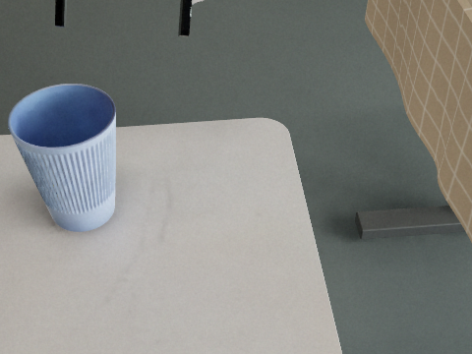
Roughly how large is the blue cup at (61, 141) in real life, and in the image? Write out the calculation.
True span ≈ 12.0 cm
Endpoints: (61, 83), (61, 228)
Span in the image = 228 - 83 = 145 px
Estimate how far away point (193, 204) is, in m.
0.624
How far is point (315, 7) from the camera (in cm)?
231.2
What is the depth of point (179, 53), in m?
2.139
